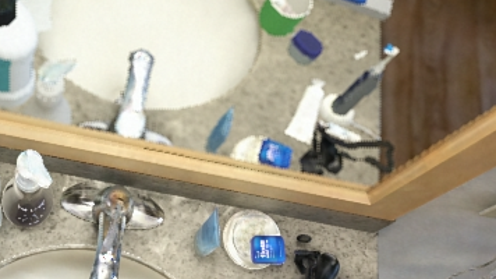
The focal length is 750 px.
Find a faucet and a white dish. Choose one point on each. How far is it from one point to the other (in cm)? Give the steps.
Faucet: at (120, 201), depth ≈ 107.3 cm
White dish: at (238, 239), depth ≈ 117.7 cm
Gap in the image plane ≈ 19.8 cm
Depth gap = 117.7 - 107.3 = 10.4 cm
Distance = √(gap in the image plane² + depth gap²) = √(19.8² + 10.4²) = 22.4 cm
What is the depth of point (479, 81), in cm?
75.6
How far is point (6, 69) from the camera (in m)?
0.902
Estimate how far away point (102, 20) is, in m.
0.760
